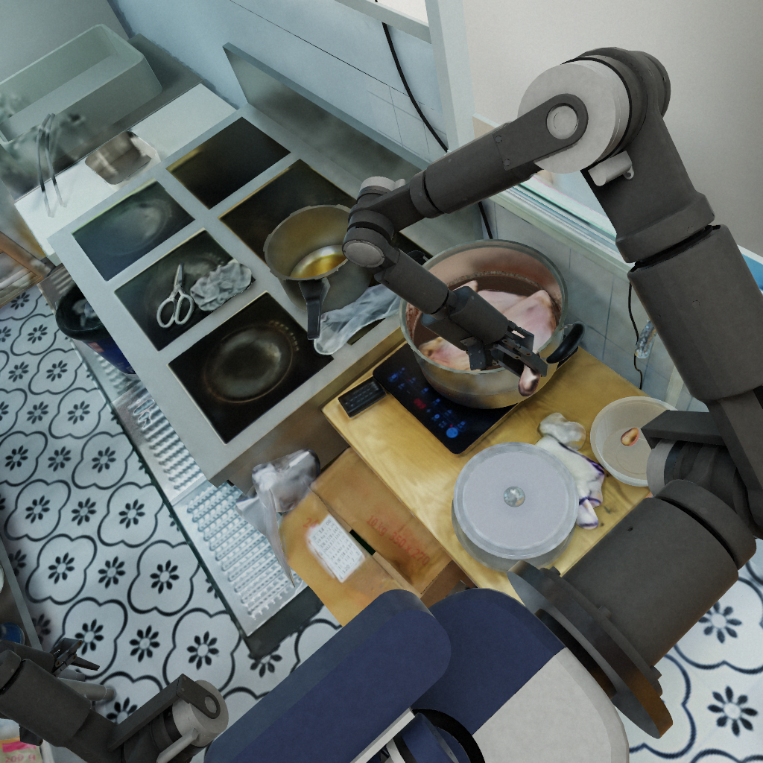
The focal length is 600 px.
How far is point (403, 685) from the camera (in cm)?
31.8
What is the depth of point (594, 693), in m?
0.433
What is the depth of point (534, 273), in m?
1.212
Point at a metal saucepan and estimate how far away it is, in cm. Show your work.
Position in the image: (308, 248)
Endpoints: (294, 211), (346, 305)
Span in pixels = sqrt((346 - 294)^2 + (305 - 211)^2) = 107 px
Physical span: about 26.3 cm
Depth = focal length * physical span / span in pixels = 600 * 26.3 / 107 = 147.5 cm
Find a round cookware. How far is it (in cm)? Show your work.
Position in the image: (502, 495)
Endpoints: (453, 500), (578, 500)
Span in pixels = 578 - 453 = 125 px
Physical span: about 22.3 cm
Depth = focal length * physical span / span in pixels = 600 * 22.3 / 125 = 107.0 cm
